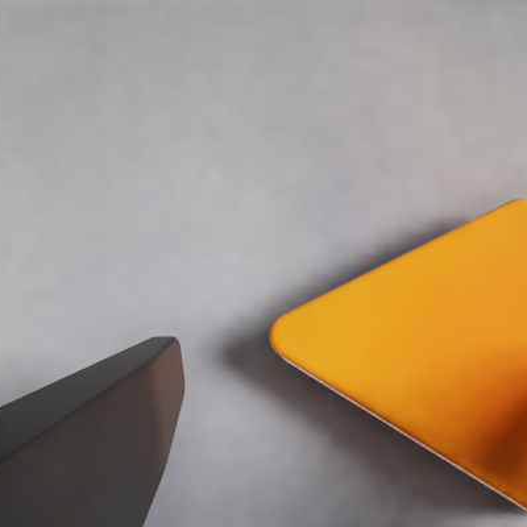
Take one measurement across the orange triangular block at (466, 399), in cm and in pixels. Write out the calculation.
Real size ≈ 5.0 cm
Edges: (396, 257), (520, 507)
Size in the image = sqrt((520 - 396)^2 + (507 - 257)^2) = 279 px
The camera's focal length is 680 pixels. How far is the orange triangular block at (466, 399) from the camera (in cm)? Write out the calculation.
Distance = focal length * real size / size in the image = 680 * 5.0 / 279 = 12.2 cm
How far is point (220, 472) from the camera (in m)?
0.135
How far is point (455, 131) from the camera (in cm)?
15.2
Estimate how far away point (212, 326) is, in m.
0.143
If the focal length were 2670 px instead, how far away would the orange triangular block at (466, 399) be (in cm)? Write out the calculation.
Distance = focal length * real size / size in the image = 2670 * 5.0 / 279 = 47.8 cm
